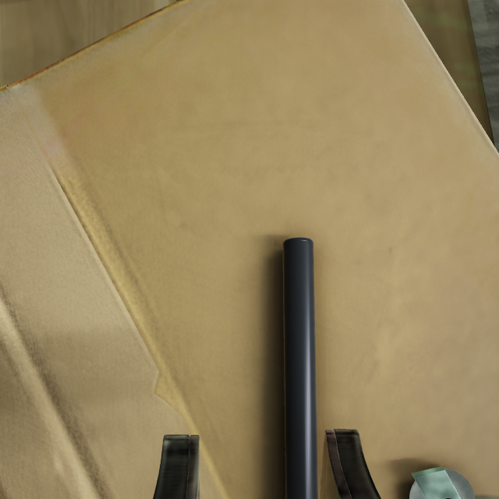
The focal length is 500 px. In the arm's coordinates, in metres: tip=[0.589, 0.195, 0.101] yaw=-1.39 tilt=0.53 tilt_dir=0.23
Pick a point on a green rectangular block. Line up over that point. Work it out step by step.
Green rectangular block: at (438, 489)
Going straight down, the gripper lands at: (261, 413)
Error right in the picture ~ 0.056 m
Error up in the picture ~ -0.021 m
Picture right, in the arm's axes = (cos(yaw), sin(yaw)) = (cos(-1.39), sin(-1.39)) = (0.180, -0.984)
Picture up, in the arm's axes = (-sin(yaw), cos(yaw)) = (0.984, 0.180)
Move = error right * picture right + error up * picture up = 0.056 * (0.180, -0.984) + (-0.021) * (0.984, 0.180) = (-0.011, -0.059) m
Target = tip + move = (0.589, 0.195) + (-0.011, -0.059) = (0.578, 0.136) m
Distance to move = sqrt((-0.011)**2 + (-0.059)**2) = 0.060 m
Already lined up (within 0.02 m)? 0.060 >= 0.02, so no
